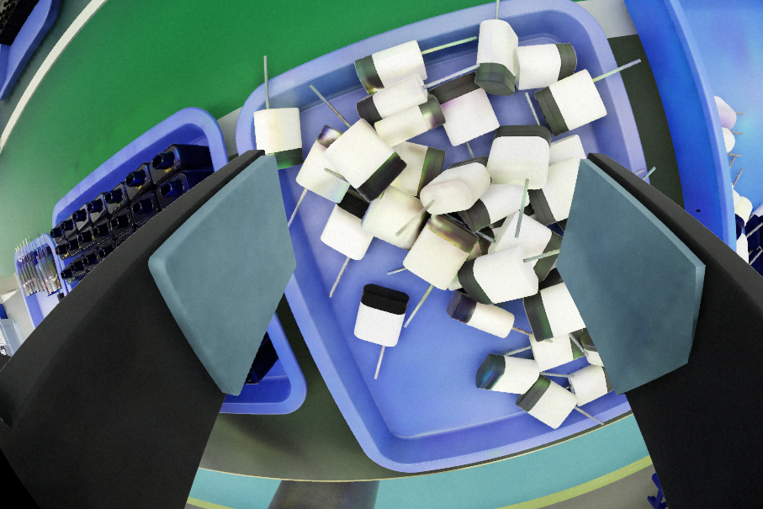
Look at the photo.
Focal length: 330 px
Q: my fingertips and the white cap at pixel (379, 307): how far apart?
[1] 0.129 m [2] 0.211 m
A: 2
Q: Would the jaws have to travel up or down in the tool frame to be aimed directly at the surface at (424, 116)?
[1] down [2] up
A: 1
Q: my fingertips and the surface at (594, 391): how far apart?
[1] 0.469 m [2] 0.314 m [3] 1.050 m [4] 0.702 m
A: 2
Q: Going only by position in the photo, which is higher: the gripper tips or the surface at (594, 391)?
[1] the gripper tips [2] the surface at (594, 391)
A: 1
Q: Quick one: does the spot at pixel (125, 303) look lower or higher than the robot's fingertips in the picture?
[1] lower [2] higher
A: 1
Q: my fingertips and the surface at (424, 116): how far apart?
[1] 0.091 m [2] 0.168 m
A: 2
